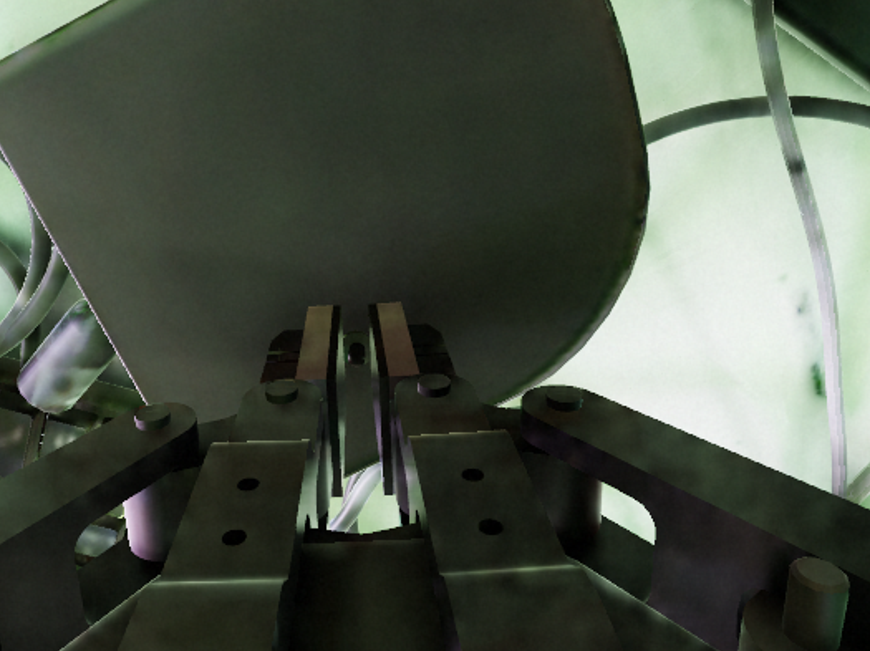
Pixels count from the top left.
> right of the claw: the dark grey cord at [764, 24]?
Yes
> up or down, tool frame, gripper line to the dark grey cord at [764, 24], how far
Give it in cm. Reply in plain English.
The TCP, moving up or down in the tool frame to center on the dark grey cord at [764, 24], needs to go 6.6 centimeters up.
> How far to go forward till I'm level with the dark grey cord at [764, 24]? Give it in cm. Reply in plain English.
To be level with the dark grey cord at [764, 24], the gripper must still advance 6.3 centimeters.
